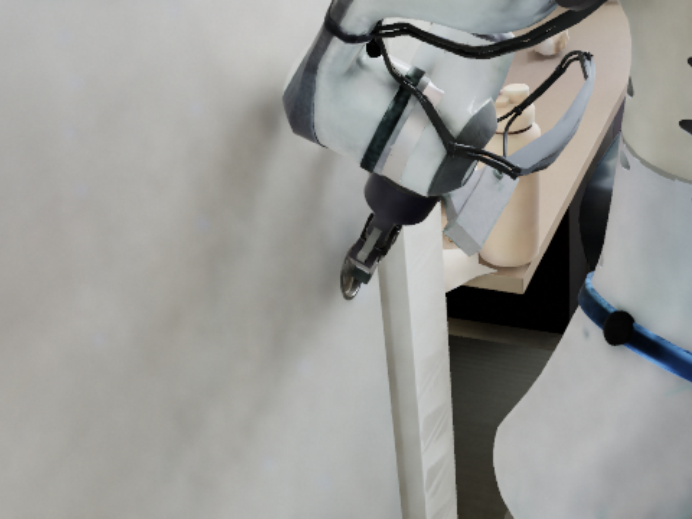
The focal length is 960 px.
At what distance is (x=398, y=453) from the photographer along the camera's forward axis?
1372 mm

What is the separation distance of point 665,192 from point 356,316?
2.218 feet

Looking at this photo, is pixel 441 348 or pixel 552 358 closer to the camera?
pixel 552 358

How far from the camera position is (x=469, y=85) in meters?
0.82

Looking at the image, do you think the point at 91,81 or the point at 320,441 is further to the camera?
the point at 320,441

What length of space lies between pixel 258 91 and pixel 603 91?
1.29 m

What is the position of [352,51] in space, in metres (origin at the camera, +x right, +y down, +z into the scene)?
(0.005, -0.165, 0.760)

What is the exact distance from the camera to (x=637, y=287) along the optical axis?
500mm

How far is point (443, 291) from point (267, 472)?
470 mm

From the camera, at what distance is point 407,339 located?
4.104 feet

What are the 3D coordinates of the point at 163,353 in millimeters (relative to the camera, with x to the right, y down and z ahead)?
(-145, 75, 758)

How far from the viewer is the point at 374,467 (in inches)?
48.91

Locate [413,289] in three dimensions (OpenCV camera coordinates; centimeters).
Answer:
(8.6, 3.8, 122.5)

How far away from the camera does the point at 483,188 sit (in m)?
0.98

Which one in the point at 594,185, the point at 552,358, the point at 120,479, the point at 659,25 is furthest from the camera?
the point at 594,185

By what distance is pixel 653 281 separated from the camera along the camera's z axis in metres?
0.49

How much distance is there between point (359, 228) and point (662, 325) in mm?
618

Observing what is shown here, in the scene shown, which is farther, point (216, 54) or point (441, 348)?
point (441, 348)

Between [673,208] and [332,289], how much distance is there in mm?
607

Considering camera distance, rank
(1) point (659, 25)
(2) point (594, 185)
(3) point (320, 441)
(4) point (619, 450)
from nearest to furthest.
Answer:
(1) point (659, 25)
(4) point (619, 450)
(3) point (320, 441)
(2) point (594, 185)

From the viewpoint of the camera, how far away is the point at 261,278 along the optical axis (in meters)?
0.89

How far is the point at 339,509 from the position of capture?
3.774 feet

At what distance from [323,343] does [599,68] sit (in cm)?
128.3
